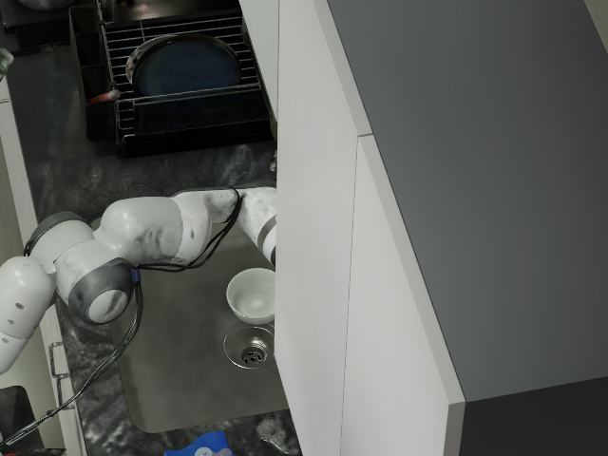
How far away from the viewer does the cabinet door at (x=393, y=299) sit? Answer in metres. Roughly is fine. Reply in plain English.
Answer: Looking through the camera, the cabinet door at (x=393, y=299) is about 2.7 m away.
Guess how far the cutlery basket at (x=89, y=74) is from the lens. Answer in metres. Roughly is fine. Reply in plain English.
Answer: The cutlery basket at (x=89, y=74) lies at roughly 4.5 m from the camera.
What's the distance to the spot at pixel (x=305, y=254) from the camera position? Answer in metres. Roughly is fine. Reply in plain English.
Answer: The range from the camera to the spot at pixel (x=305, y=254) is 3.2 m.
How far away from the viewer does the spot at pixel (x=65, y=306) sit? Answer in metres. Roughly is fine. Reply in plain English.
Answer: Measured from the camera, the spot at pixel (x=65, y=306) is 4.3 m away.
At what distance from the camera does the spot at pixel (x=57, y=118) appear? Answer in metres. Roughly is fine. Reply in plain English.
Answer: The range from the camera to the spot at pixel (x=57, y=118) is 4.6 m.
Depth order question: does the spot at pixel (x=287, y=304) come after the spot at pixel (x=174, y=443) going away from the camera? Yes or no?
Answer: No.
Can you tell if the spot at pixel (x=296, y=150) is closer to the camera than the spot at pixel (x=218, y=320)? Yes or no?
Answer: Yes.
